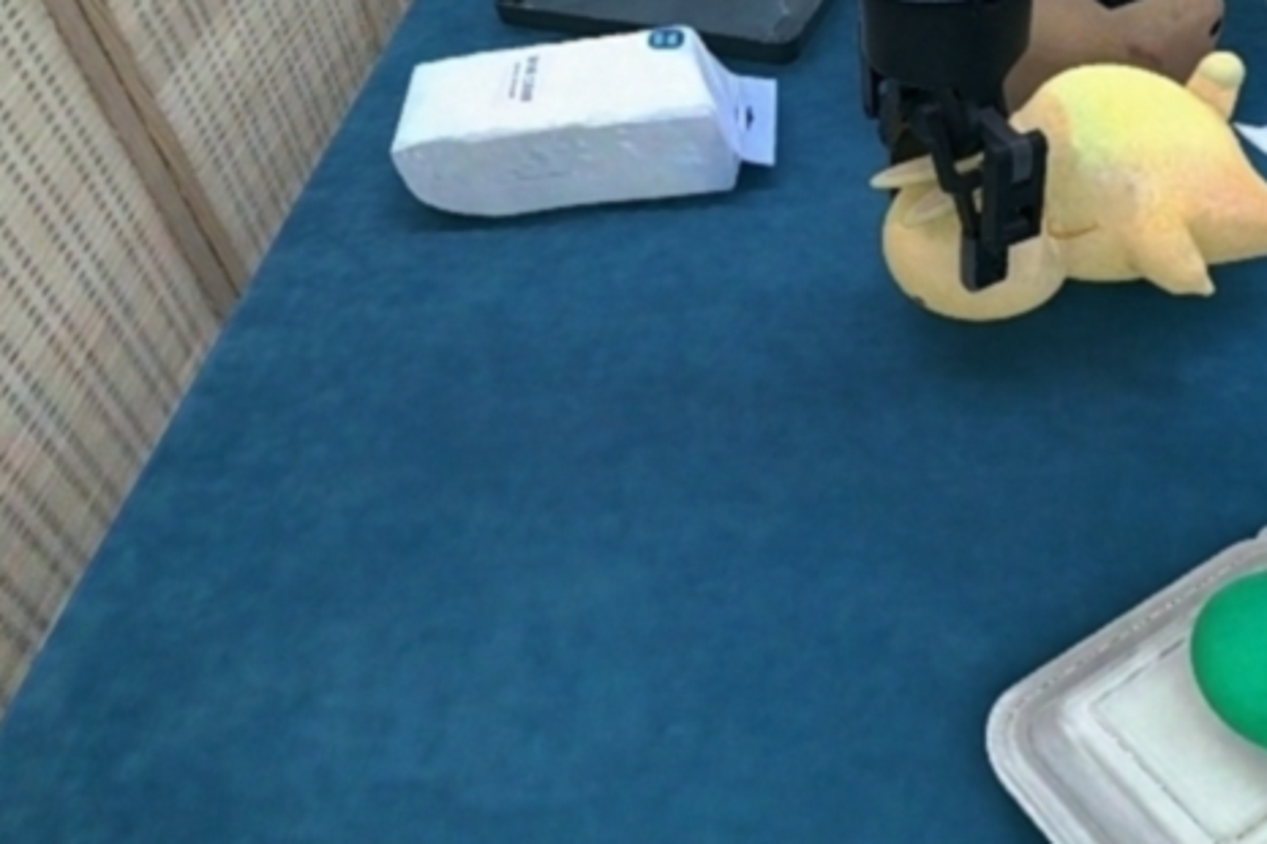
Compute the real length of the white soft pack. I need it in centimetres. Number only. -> 27
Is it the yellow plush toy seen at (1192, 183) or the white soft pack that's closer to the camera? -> yellow plush toy
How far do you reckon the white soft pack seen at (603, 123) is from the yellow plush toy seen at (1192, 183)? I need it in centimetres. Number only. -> 35
